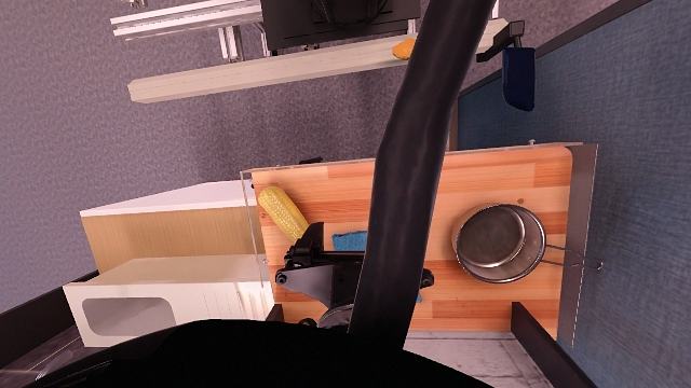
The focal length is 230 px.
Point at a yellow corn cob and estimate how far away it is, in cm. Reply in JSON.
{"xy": [273, 202], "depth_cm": 27.7}
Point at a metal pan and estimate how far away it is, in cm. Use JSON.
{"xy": [478, 243], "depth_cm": 29.2}
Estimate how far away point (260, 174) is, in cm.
30.5
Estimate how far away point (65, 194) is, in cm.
97.5
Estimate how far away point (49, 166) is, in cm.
95.4
